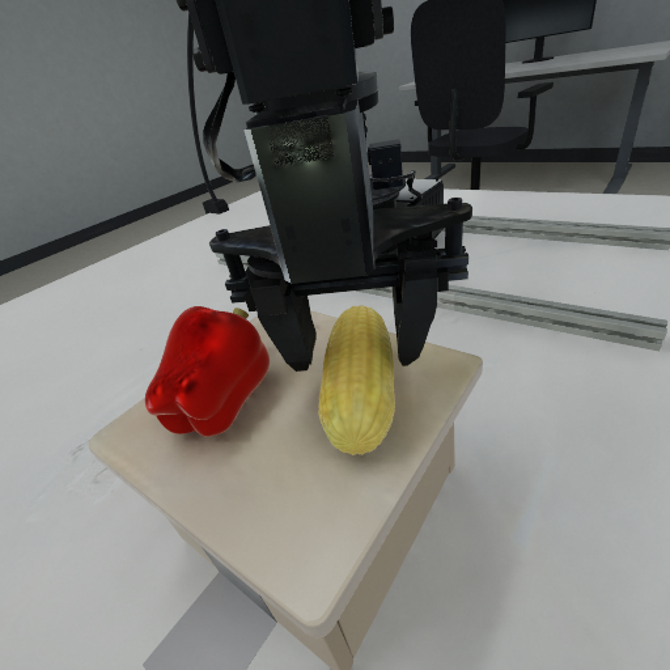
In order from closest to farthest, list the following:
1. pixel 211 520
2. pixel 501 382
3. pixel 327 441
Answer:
1. pixel 211 520
2. pixel 327 441
3. pixel 501 382

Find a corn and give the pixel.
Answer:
(360, 370)

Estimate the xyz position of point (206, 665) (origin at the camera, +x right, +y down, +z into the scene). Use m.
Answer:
(-0.067, 0.173, 0.204)

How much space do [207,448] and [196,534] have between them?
0.043 metres

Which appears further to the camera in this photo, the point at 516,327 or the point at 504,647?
the point at 516,327

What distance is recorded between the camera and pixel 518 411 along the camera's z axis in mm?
306

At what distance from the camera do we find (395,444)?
6.74 inches

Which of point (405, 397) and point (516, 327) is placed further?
point (516, 327)

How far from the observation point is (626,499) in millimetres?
239

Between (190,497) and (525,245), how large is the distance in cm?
52.1

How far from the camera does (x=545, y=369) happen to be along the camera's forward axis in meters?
0.338

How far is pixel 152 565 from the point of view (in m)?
0.252

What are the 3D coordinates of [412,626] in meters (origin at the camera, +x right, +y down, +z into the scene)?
(0.041, 0.152, 0.204)

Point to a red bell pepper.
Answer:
[207,397]

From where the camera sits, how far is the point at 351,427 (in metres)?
0.150

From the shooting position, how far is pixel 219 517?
0.156m

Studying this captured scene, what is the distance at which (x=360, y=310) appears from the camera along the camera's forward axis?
204 millimetres

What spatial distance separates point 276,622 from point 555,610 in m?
0.147

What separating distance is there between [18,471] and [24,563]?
0.329ft
